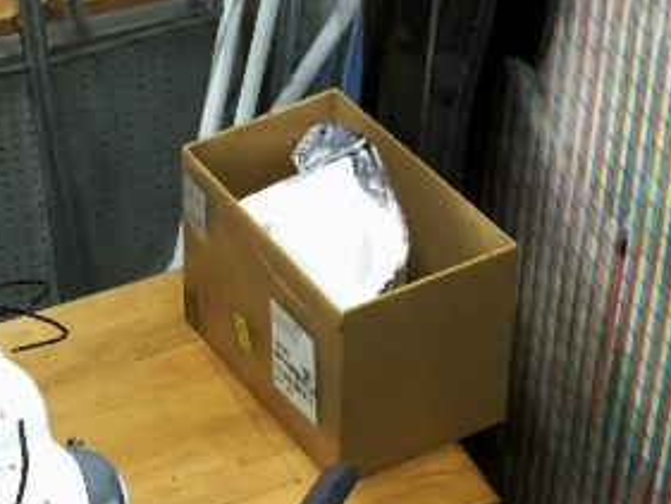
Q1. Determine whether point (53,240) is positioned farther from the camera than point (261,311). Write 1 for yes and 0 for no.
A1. 1

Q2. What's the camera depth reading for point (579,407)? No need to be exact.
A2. 13ft.

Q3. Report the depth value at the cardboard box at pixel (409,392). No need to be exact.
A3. 12ft.

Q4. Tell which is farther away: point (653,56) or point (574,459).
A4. Point (574,459).

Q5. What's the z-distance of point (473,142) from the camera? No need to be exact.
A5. 13ft.

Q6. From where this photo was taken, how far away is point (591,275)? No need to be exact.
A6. 12ft.

